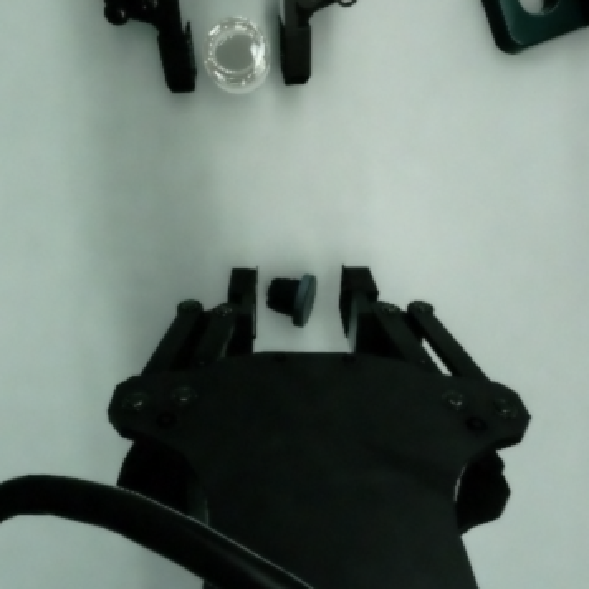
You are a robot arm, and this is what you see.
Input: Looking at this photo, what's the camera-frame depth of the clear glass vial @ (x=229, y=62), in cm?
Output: Roughly 18.3 centimeters.
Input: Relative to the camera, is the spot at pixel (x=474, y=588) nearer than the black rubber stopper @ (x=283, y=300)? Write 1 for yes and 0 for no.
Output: 1
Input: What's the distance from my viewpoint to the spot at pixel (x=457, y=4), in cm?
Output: Roughly 18.3 centimeters.
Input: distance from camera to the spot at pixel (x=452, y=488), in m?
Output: Roughly 0.108 meters.
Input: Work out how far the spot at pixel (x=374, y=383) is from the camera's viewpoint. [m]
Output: Roughly 0.132 meters.
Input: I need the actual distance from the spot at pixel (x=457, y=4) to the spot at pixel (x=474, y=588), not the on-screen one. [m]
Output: Roughly 0.173 meters.
